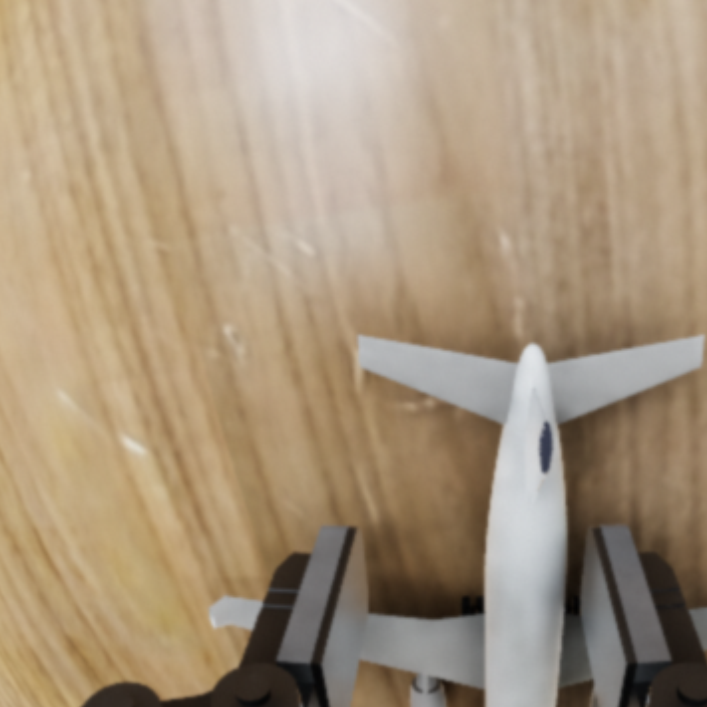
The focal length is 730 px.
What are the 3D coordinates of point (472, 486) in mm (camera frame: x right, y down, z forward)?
(24, 27, 142)

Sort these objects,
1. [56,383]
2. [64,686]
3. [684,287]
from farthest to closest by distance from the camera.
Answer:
[64,686] > [56,383] > [684,287]

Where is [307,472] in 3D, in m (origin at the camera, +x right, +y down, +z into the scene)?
(-0.010, 0.024, 0.148)

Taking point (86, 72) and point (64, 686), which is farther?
point (64, 686)

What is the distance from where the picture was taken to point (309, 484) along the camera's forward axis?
149 millimetres

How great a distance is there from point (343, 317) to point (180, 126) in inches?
1.82

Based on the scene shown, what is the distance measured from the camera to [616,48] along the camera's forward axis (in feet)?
0.355

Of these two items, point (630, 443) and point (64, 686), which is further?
point (64, 686)

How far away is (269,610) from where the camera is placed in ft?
0.369

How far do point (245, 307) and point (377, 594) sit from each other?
0.070 meters

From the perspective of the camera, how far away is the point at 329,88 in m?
0.119

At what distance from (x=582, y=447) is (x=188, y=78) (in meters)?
0.101

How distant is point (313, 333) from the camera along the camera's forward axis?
0.447ft

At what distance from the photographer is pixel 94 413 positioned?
0.152 metres

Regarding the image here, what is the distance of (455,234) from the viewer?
12.5 cm

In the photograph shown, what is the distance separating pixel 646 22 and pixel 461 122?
3.6 cm

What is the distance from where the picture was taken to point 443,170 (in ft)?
0.398

